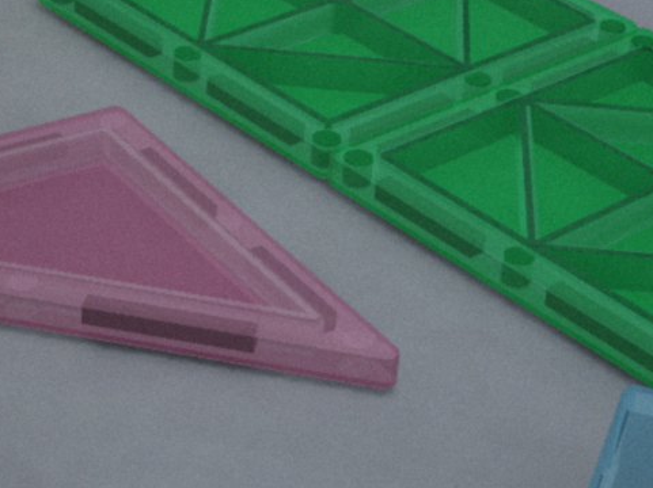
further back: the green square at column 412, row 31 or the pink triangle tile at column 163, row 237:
green square
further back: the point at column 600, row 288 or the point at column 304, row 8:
point at column 304, row 8
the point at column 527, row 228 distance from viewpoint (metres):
0.321
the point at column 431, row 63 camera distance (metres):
0.362
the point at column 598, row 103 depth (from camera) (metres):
0.355
